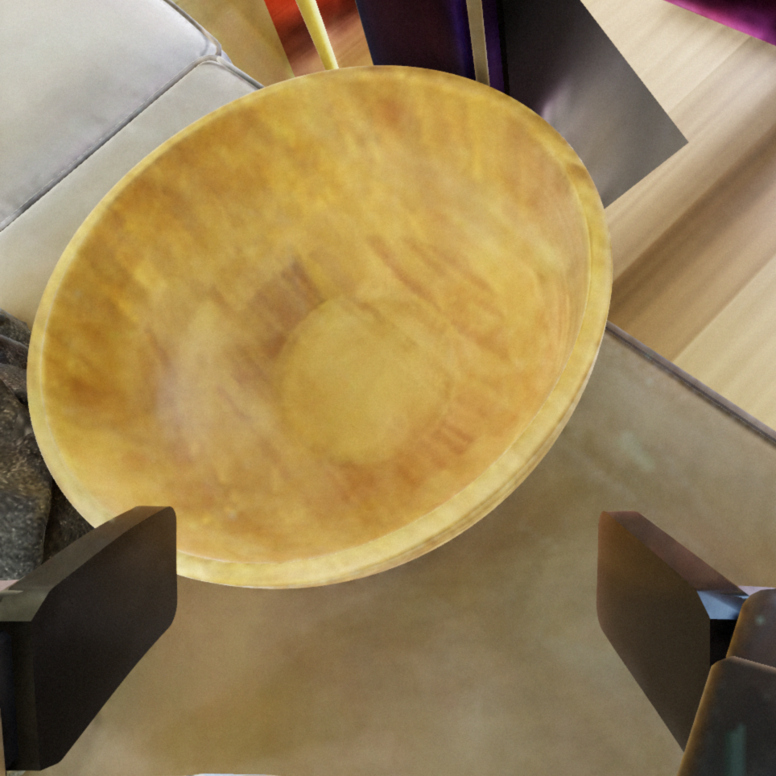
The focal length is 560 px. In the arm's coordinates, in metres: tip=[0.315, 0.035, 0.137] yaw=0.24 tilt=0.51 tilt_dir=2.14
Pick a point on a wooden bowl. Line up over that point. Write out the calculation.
Wooden bowl: pixel (443, 230)
Going straight down, the gripper lands at: (472, 590)
Gap right in the image: about -0.006 m
Gap up in the image: about 0.214 m
Image right, in the arm's axes = (cos(yaw), sin(yaw)) = (cos(0.24), sin(0.24)) = (0.971, 0.238)
Image up, in the arm's axes = (-sin(yaw), cos(yaw)) = (-0.238, 0.971)
Move = gap right * image right + gap up * image up = -0.006 * (0.971, 0.238) + 0.214 * (-0.238, 0.971) = (-0.057, 0.206) m
Goal = tip + move = (0.315, 0.035) + (-0.057, 0.206) = (0.258, 0.241) m
Length of the move = sqrt((-0.057)^2 + 0.206^2) = 0.214 m
Lined up before the move (within 0.02 m)? 0.214 >= 0.02, so no
